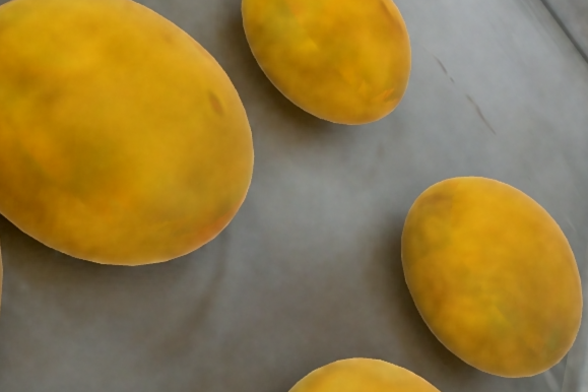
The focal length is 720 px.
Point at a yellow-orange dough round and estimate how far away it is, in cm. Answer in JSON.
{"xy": [497, 241], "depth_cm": 22.3}
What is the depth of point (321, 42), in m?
0.226
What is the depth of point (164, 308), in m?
0.167
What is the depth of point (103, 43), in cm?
14.3
